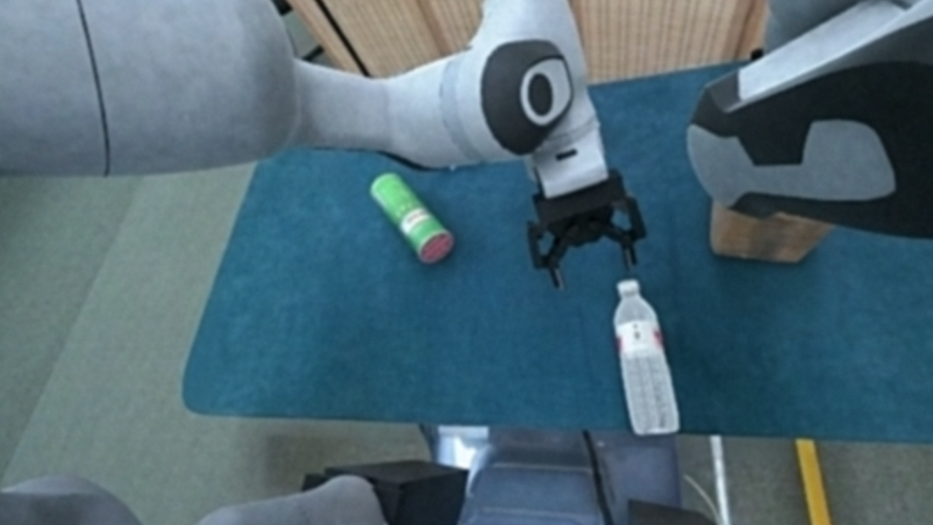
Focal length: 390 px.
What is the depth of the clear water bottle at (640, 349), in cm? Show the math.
True size: about 19.9 cm
Endpoints: (629, 293), (657, 433)
Size in pixels = sqrt((657 - 629)^2 + (433 - 293)^2) = 143 px
Distance = focal length * true size / size in pixels = 390 * 19.9 / 143 = 54.3 cm
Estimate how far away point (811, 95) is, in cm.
13.3
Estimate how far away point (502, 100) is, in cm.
30.3
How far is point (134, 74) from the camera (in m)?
0.141
